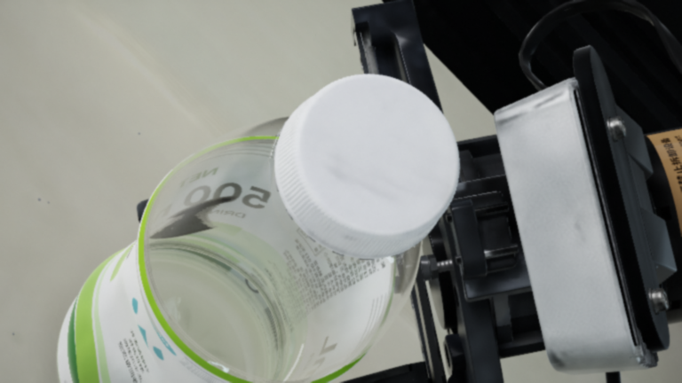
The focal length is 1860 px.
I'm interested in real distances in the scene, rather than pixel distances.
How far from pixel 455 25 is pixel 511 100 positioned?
0.186ft

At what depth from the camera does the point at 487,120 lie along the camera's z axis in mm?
777

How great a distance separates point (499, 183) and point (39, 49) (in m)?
0.223

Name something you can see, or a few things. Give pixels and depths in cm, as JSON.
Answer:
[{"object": "bottle cap", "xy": [392, 137], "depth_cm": 41.1}]

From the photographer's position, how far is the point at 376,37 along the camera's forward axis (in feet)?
1.821

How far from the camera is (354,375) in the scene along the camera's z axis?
0.684m

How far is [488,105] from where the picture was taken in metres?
1.127

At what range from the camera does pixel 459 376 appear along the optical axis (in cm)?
53.5

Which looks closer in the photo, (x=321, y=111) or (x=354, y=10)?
(x=321, y=111)

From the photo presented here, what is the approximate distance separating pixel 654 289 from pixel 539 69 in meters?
0.684

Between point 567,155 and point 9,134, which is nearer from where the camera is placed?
point 567,155

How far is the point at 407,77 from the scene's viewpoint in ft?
1.789

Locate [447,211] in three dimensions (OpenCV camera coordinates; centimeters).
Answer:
(2.9, 0.6, 51.6)

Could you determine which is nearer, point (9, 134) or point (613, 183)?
point (613, 183)

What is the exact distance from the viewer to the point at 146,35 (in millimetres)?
701

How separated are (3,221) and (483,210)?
0.198 m

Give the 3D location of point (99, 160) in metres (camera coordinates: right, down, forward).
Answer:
(-0.087, -0.011, 0.665)

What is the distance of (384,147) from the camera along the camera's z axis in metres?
0.410
